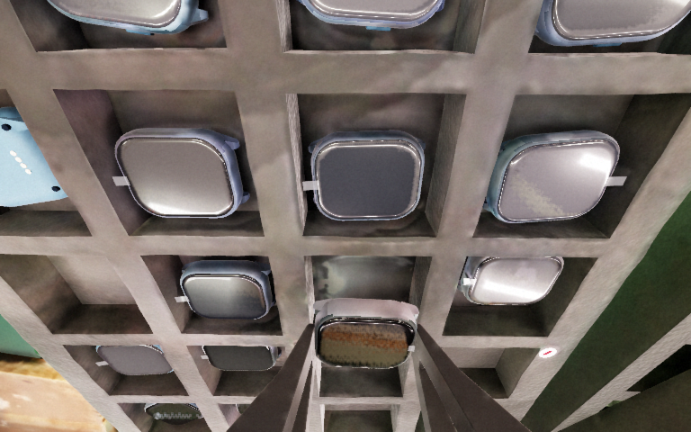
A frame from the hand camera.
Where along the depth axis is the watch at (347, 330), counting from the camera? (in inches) 5 inches from the camera.
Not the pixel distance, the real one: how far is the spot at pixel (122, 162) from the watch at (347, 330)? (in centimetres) About 11 centimetres.
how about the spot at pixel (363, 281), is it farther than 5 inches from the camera yes
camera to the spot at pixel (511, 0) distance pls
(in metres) I'd estimate 0.08 metres.
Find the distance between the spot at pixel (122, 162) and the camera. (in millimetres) Around 109 millimetres.
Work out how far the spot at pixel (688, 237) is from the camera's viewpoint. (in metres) Somewhere near 0.15 metres.
